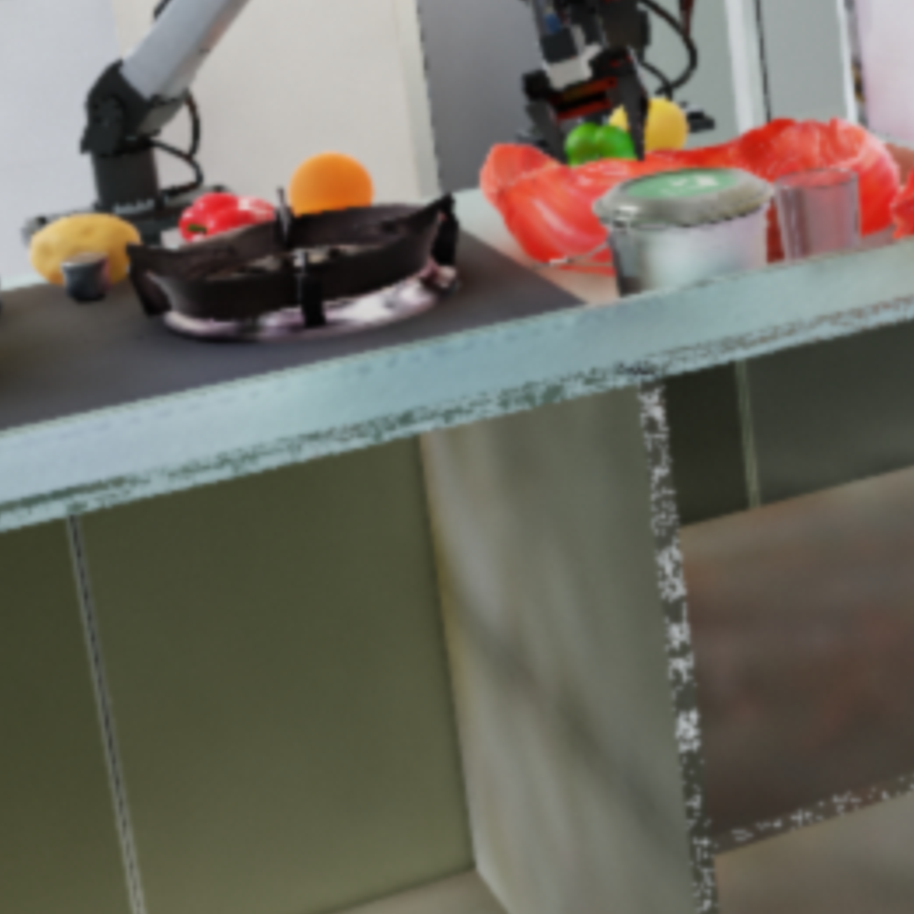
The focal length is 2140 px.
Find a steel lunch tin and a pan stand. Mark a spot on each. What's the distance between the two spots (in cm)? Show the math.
Steel lunch tin: pixel (660, 253), depth: about 158.2 cm
Pan stand: pixel (229, 302), depth: about 163.2 cm
Difference across the image: about 33.1 cm
Depth difference = 163.2 - 158.2 = 5.0 cm
Distance = sqrt(difference across the image^2 + depth difference^2) = sqrt(33.1^2 + 5.0^2) = 33.5 cm
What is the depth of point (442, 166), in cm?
310.5
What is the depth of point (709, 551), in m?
2.16
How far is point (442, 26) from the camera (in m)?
3.10
